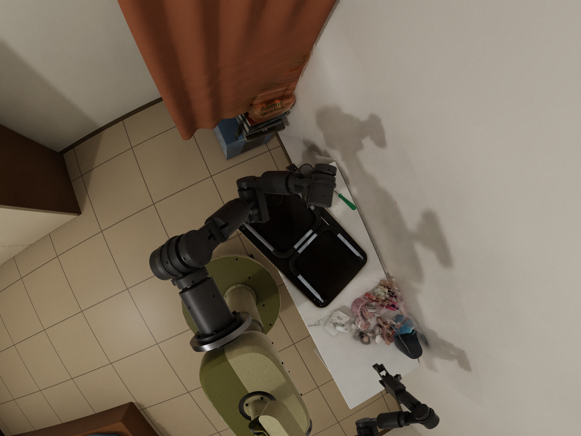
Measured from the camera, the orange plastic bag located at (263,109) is 1.4 meters away.
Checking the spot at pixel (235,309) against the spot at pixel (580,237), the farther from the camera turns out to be the spot at pixel (235,309).
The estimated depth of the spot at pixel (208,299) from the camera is 0.6 meters.
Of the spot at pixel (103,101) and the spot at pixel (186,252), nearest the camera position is the spot at pixel (186,252).
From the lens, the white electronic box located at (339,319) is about 1.3 meters away.
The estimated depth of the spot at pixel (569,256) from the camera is 0.4 meters.
